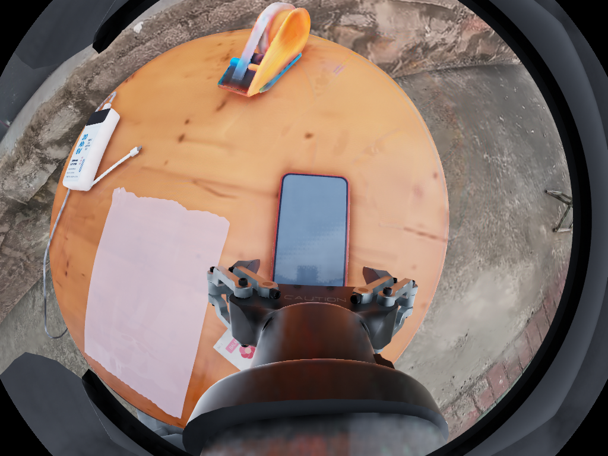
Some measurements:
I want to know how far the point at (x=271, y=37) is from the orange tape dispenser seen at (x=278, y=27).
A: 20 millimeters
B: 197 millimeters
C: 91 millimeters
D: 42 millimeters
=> A
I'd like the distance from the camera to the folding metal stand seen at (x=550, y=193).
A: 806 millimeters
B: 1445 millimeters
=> A
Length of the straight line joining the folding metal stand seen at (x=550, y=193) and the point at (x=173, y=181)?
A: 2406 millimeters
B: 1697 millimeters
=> B
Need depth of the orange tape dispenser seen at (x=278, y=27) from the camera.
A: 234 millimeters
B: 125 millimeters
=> A
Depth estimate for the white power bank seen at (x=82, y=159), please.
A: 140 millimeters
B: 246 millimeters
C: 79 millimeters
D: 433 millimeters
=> B
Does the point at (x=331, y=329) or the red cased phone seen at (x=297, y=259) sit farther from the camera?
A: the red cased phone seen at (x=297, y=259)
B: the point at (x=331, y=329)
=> A
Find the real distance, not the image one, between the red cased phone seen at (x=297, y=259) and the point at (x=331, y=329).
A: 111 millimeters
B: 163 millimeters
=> B
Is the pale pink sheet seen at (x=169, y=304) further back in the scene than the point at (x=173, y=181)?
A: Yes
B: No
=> B
